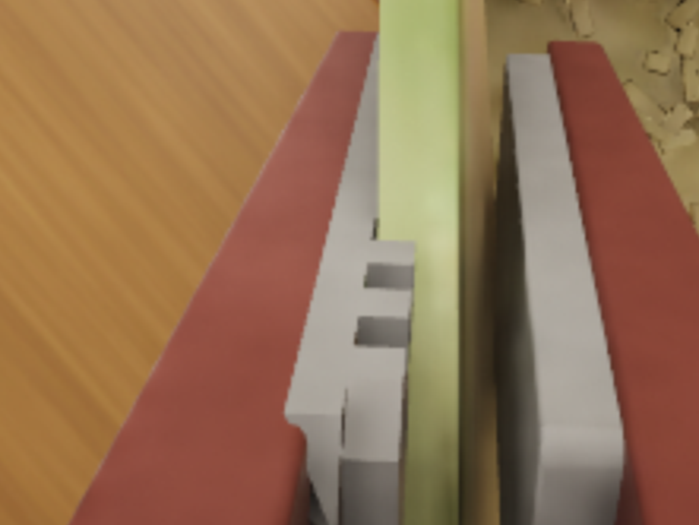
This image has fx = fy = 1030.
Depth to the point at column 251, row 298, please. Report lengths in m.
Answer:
0.043 m
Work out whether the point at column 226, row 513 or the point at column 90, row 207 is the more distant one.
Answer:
the point at column 90, row 207
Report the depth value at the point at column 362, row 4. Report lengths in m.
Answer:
0.261 m
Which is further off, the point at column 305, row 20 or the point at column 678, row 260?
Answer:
the point at column 305, row 20
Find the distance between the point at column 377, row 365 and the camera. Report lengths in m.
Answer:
0.039 m
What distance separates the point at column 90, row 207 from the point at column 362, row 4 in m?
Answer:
0.084 m
